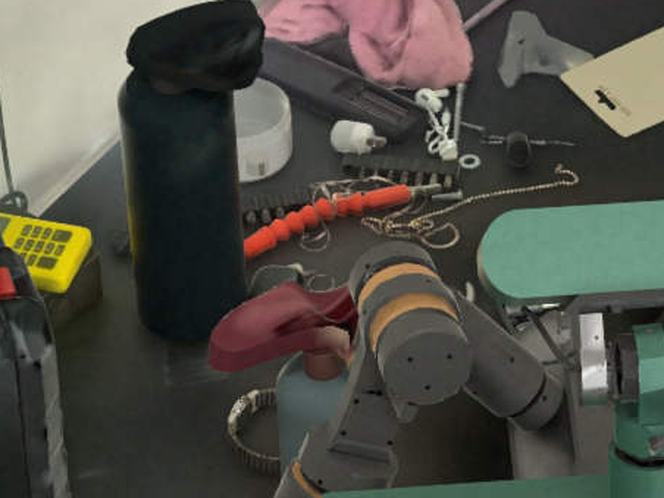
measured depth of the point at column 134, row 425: 2.42 meters
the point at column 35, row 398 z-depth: 2.13 meters
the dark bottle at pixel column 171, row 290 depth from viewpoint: 2.45 meters
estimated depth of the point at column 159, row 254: 2.43 meters
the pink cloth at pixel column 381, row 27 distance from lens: 2.72 meters
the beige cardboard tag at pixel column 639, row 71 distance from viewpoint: 2.71 meters
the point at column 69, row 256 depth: 2.48 meters
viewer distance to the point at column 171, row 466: 2.39 meters
